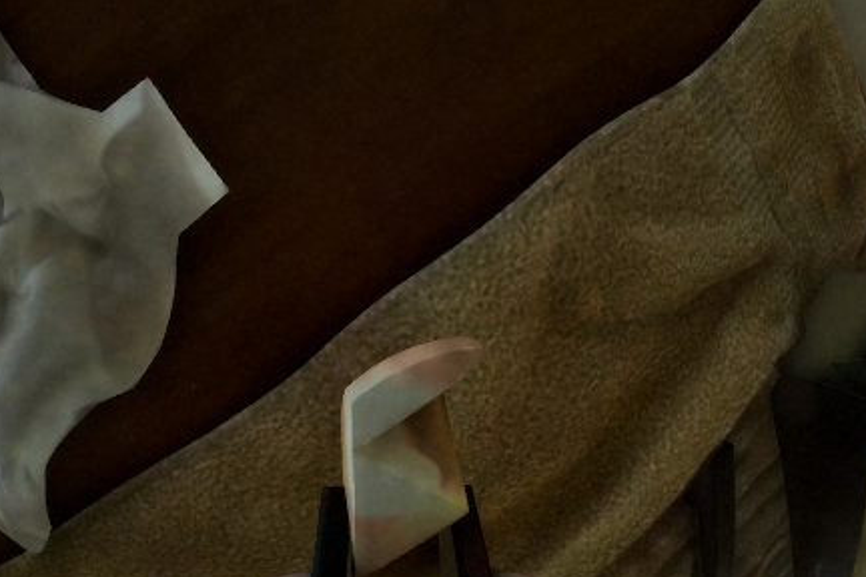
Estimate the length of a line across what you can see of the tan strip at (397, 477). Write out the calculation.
Real size: about 2.6 cm
Edge pixels: (342, 472), (462, 483)
Size in the image = sqrt((462 - 342)^2 + (483 - 472)^2) = 121 px
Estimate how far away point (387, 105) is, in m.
0.161
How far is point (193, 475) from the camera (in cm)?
16.7
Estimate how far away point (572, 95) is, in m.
0.172
